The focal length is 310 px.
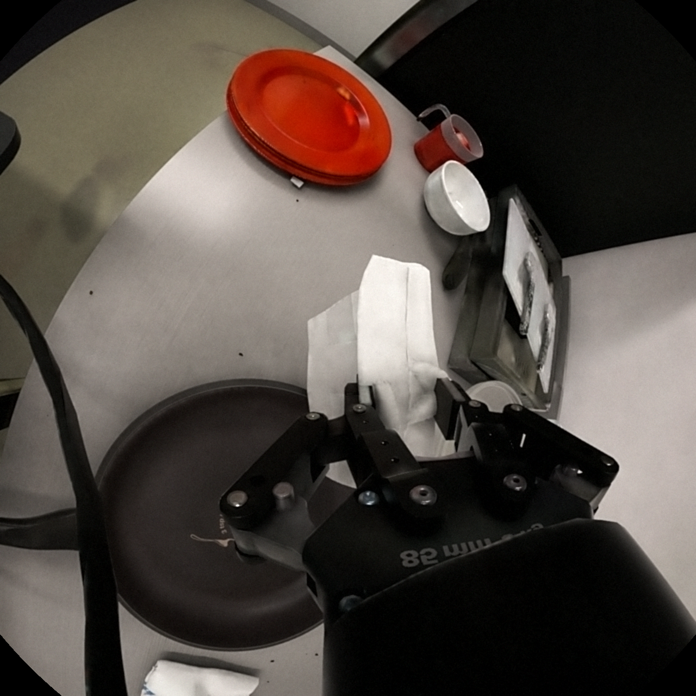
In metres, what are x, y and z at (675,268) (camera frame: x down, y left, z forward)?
(-0.187, -0.768, 0.419)

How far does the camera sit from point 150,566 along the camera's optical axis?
0.719 ft

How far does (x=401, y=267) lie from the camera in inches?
6.54

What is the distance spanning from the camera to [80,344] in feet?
0.705

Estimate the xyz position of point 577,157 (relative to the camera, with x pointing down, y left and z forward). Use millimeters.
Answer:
(-409, -493, 448)

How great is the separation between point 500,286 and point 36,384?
615 mm

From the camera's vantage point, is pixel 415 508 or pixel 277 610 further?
pixel 277 610

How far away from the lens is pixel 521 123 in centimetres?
45.2

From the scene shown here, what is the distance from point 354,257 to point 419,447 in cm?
29.1

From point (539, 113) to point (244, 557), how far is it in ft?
2.474

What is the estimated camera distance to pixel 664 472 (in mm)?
313

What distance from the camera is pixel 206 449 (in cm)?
27.5

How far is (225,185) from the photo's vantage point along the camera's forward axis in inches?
11.91

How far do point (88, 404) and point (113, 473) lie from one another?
0.232 feet

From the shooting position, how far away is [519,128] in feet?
1.528

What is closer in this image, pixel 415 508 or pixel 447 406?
pixel 415 508

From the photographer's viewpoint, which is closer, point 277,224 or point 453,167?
point 277,224
